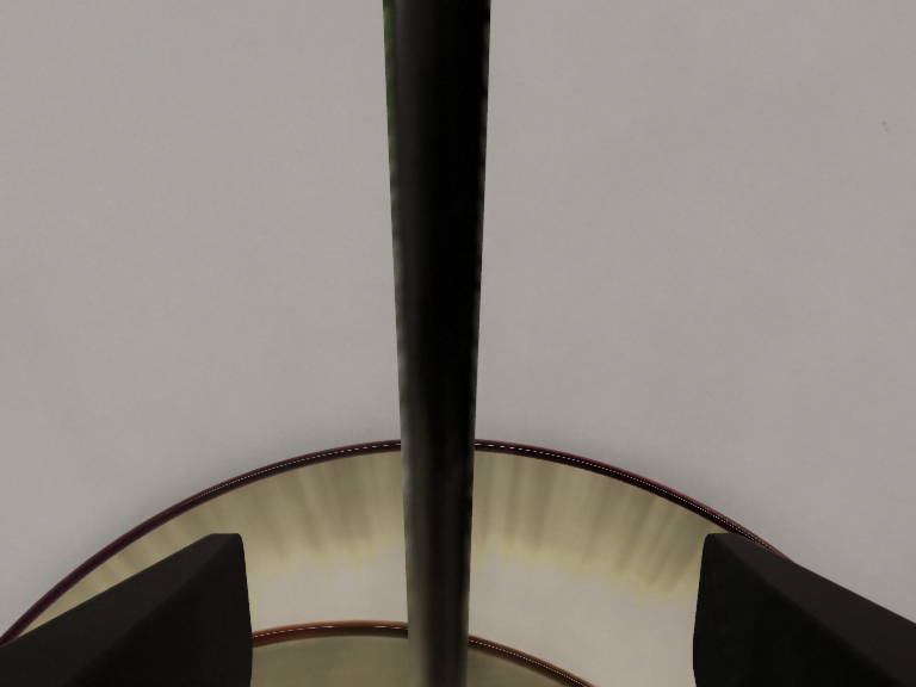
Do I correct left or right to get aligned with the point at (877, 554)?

Right, as far as I can tell.

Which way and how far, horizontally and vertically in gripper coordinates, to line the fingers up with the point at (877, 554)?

Go 8.0 centimeters right and 6.0 centimeters down.

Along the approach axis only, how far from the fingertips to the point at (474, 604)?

About 7.6 centimeters, forward only.

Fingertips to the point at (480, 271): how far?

Roughly 3.4 centimeters.

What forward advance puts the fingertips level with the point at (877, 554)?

Estimated 9.4 centimeters.

